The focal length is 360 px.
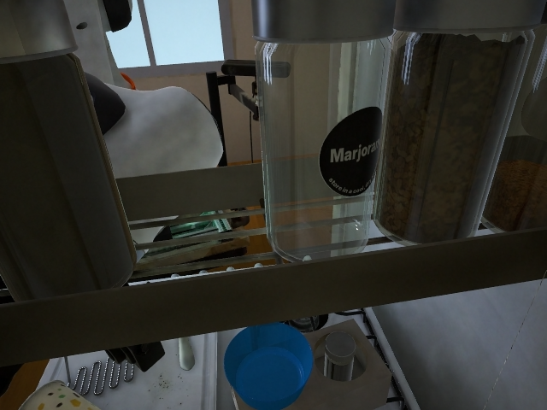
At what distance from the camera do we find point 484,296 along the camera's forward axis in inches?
18.03

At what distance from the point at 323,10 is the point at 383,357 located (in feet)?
2.177

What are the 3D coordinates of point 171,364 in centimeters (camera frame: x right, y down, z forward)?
(-17.1, 26.7, 59.9)

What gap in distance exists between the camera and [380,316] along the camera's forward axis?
0.818 m

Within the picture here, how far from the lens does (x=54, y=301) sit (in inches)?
4.13

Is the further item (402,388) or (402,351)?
(402,351)

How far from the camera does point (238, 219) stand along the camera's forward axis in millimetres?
1126

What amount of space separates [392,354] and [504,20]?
654 millimetres

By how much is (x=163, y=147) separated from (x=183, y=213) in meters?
0.107

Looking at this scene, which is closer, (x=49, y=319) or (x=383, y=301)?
(x=49, y=319)

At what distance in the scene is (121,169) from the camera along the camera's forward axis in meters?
0.266

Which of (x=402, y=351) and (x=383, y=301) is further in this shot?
(x=402, y=351)

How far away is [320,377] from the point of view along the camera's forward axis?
0.508 meters

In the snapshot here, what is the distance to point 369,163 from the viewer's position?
118 mm

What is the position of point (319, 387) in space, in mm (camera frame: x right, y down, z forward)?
(64, 253, 498)

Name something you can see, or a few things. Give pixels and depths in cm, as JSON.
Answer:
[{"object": "blue bowl", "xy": [278, 367], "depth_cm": 51.9}, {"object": "metal spoon", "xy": [188, 356], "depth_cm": 60.6}, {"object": "empty spice jar", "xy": [320, 159], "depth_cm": 11.0}]

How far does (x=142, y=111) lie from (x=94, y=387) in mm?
494

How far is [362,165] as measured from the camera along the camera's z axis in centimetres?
11.5
